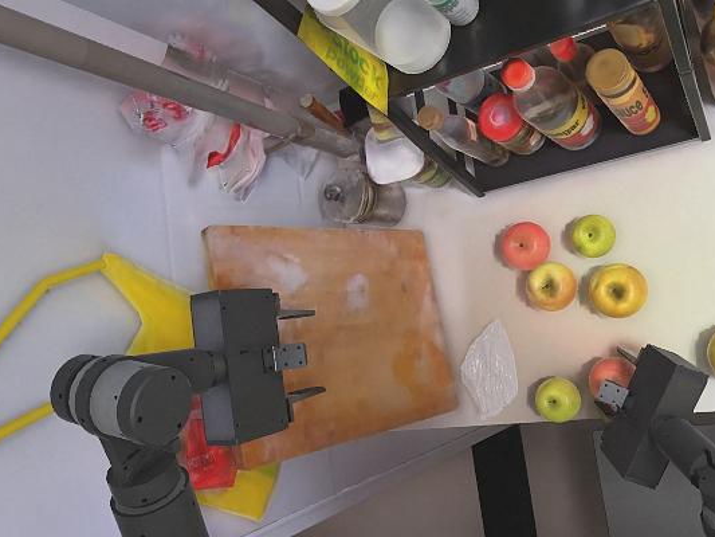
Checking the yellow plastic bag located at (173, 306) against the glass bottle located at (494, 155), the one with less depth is the yellow plastic bag.
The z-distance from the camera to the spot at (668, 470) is 133.2cm.
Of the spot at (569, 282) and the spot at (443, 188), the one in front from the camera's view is the spot at (569, 282).
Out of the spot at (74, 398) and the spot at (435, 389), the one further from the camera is the spot at (435, 389).
